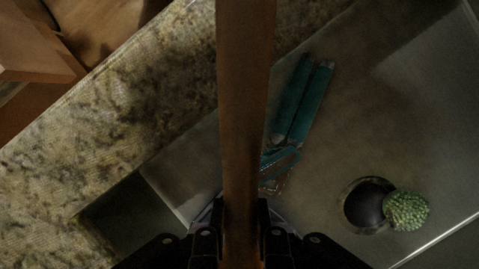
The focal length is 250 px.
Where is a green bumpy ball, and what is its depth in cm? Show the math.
Location: (397, 213)
Edge pixels: (406, 189), (406, 229)
Size in the image = 229 − 189 = 40 px
Physical size ≈ 6.1 cm
Depth = focal length × physical size ÷ size in the image = 250 × 6.1 ÷ 40 = 38.1 cm
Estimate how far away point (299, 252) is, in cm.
12.0
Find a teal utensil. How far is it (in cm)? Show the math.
Location: (276, 168)
Edge pixels: (275, 118), (308, 130)
Size in the image = √((308 − 275)² + (130 − 118)²) = 35 px
Physical size ≈ 5.0 cm
Depth = focal length × physical size ÷ size in the image = 250 × 5.0 ÷ 35 = 35.7 cm
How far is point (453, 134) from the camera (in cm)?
37.6
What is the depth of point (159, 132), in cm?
22.2
